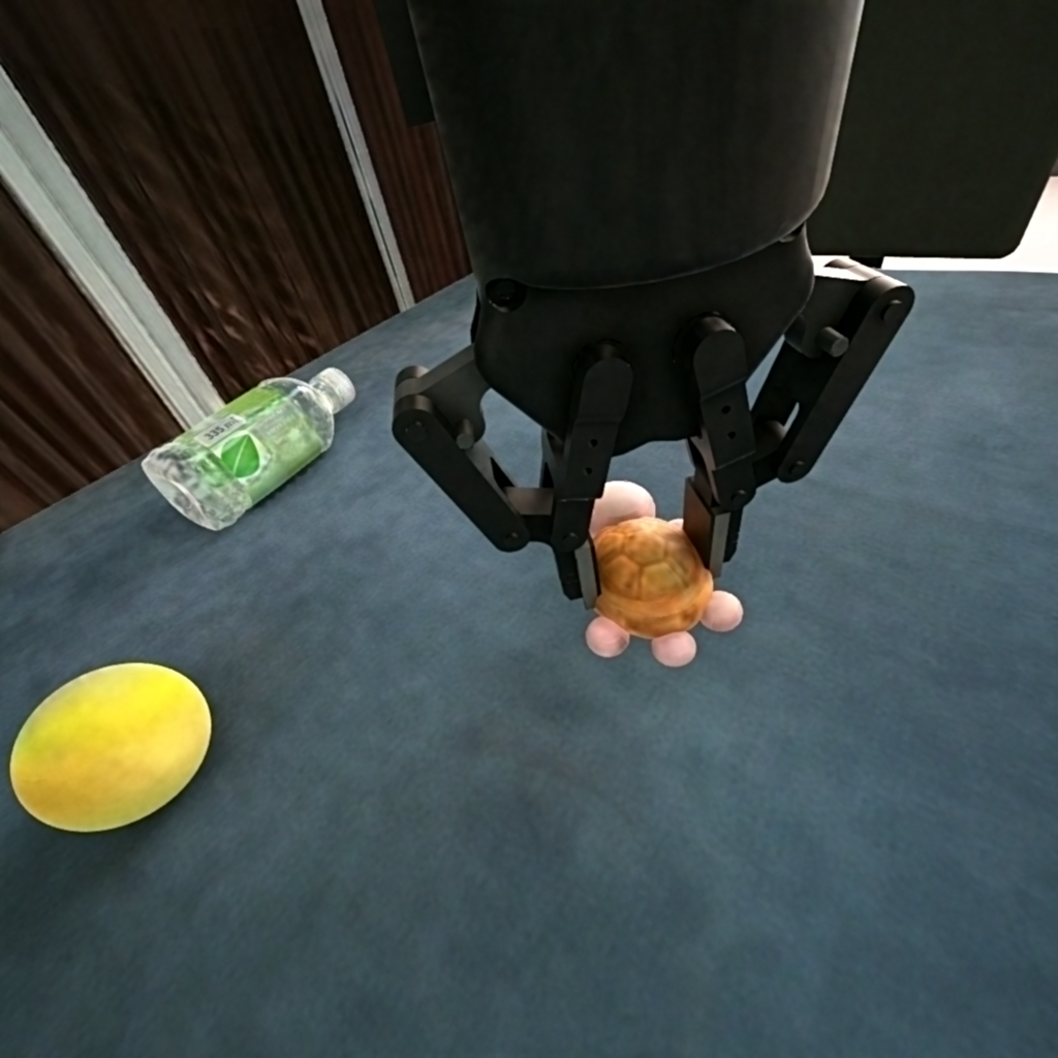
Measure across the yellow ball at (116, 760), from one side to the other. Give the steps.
Actual size ~ 6.0 cm
Edge pixels: (76, 678), (144, 816)
Size in the image = sqrt((144 - 76)**2 + (816 - 678)**2) = 154 px
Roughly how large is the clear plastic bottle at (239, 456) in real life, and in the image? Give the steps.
Actual size ~ 14.4 cm
Edge pixels: (169, 501), (335, 397)
Size in the image = sqrt((335 - 169)**2 + (501 - 397)**2) = 196 px
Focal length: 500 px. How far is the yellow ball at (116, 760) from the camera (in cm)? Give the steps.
Distance from the camera = focal length * actual size / size in the image = 500 * 6.0 / 154 = 19.5 cm
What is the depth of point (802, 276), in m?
0.115
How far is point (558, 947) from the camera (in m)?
0.160
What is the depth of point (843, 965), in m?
0.145
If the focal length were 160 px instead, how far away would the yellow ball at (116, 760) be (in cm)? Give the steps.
Distance from the camera = focal length * actual size / size in the image = 160 * 6.0 / 154 = 6.2 cm
